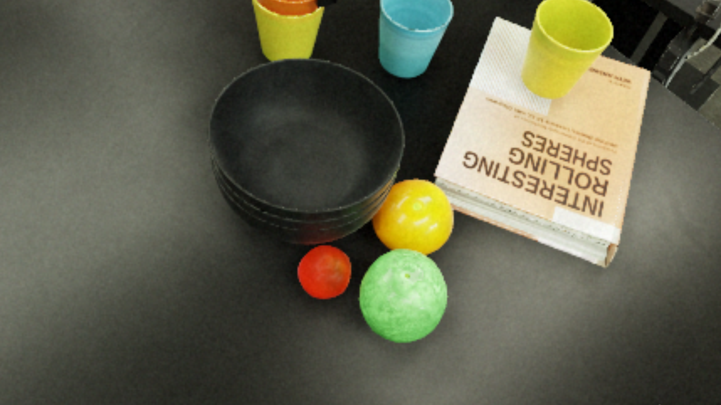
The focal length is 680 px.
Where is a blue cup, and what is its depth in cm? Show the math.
Location: (426, 7)
Endpoints: (380, 28), (444, 28)
Apparent span = 444 − 380 = 64 px
True span ≈ 6.9 cm
Distance from the camera = focal length × true span ÷ apparent span = 680 × 6.9 ÷ 64 = 73.3 cm
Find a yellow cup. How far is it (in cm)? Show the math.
Location: (570, 22)
Endpoints: (532, 23), (587, 68)
Apparent span = √((587 − 532)² + (68 − 23)²) = 71 px
True span ≈ 7.1 cm
Distance from the camera = focal length × true span ÷ apparent span = 680 × 7.1 ÷ 71 = 68.0 cm
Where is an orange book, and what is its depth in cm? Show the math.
Location: (496, 136)
Endpoints: (461, 106), (631, 171)
Apparent span = √((631 − 461)² + (171 − 106)²) = 182 px
True span ≈ 18.4 cm
Distance from the camera = focal length × true span ÷ apparent span = 680 × 18.4 ÷ 182 = 68.7 cm
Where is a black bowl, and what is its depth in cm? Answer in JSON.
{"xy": [313, 138], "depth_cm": 66.7}
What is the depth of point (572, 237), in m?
0.666
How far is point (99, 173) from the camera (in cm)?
65.5
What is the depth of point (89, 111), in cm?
69.0
